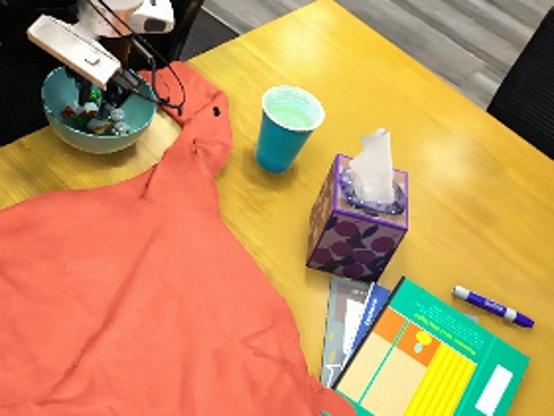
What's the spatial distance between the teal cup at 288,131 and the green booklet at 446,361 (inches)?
approx 15.5 inches
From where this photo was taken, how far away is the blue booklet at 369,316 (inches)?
Looks like 47.8 inches.
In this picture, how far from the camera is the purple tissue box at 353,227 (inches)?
Roughly 46.7 inches from the viewpoint.
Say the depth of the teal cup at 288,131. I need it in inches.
Approximately 50.4 inches.
